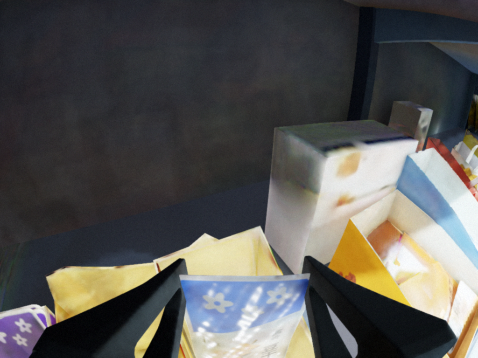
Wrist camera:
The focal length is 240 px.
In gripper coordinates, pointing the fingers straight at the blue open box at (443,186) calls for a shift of 11.1in to the right and 0.8in down.
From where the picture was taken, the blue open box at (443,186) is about 10.0in away.
